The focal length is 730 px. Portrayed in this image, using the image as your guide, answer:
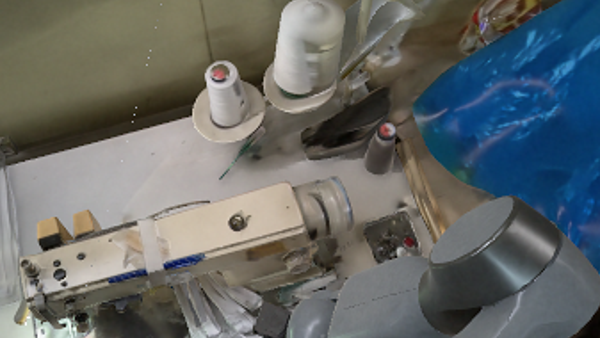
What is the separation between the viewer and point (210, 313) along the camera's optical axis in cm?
120.1

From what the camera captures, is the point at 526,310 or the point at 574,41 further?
the point at 574,41

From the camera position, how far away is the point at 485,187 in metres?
1.308

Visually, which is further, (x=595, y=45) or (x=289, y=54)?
(x=595, y=45)

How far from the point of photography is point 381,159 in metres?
1.315

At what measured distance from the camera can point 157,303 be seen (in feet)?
4.115

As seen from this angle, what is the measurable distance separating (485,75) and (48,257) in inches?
31.91

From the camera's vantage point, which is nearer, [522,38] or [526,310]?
[526,310]

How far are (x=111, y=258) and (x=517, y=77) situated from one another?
30.91 inches

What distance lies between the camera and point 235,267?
1.135 m

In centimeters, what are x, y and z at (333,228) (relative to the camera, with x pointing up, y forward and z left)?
(-9.2, 112.7, -5.2)

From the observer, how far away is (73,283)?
3.434 feet

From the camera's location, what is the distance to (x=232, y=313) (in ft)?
3.950

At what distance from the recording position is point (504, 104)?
1333mm

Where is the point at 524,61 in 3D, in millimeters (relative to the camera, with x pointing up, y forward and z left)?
(199, 1347, -413)

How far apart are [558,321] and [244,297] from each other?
0.694 meters

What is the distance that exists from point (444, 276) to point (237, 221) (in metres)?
0.509
